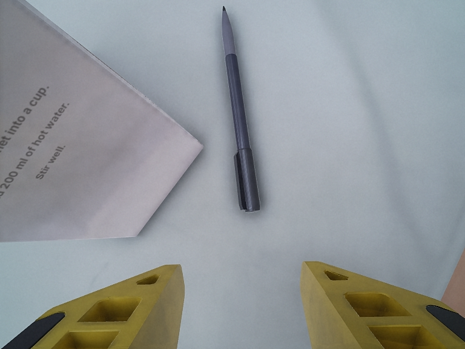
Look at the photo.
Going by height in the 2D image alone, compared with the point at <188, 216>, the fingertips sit lower.
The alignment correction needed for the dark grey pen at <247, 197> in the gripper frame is 5 mm to the right and 18 mm down.
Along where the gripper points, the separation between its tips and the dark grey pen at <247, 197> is 77 mm.
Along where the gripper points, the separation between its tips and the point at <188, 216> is 86 mm.
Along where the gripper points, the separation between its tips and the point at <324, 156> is 92 mm.
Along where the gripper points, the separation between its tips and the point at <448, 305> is 33 mm.
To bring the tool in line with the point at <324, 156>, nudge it right.
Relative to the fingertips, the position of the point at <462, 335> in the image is lower.
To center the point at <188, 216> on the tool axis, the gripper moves 33 mm to the left and 39 mm down.
